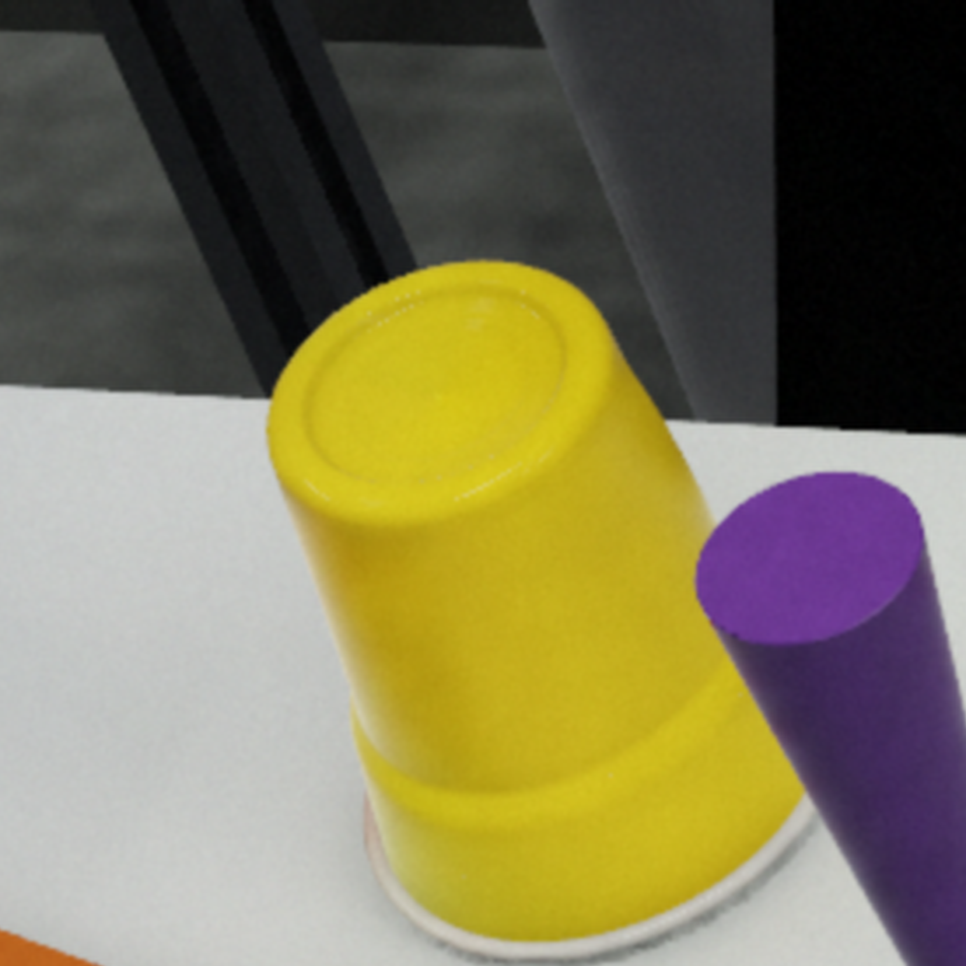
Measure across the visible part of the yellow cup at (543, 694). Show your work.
Actual size: about 10.3 cm
Opposite edges: (401, 276), (629, 945)
Size in the image = sqrt((629 - 401)^2 + (945 - 276)^2) = 707 px
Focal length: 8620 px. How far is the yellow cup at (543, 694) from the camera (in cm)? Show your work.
Distance from the camera = focal length * actual size / size in the image = 8620 * 10.3 / 707 = 125.6 cm
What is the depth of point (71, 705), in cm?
132.2
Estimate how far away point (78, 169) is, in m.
2.588
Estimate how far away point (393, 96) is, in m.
2.569
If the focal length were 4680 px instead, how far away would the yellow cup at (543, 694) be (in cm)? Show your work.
Distance from the camera = focal length * actual size / size in the image = 4680 * 10.3 / 707 = 68.2 cm
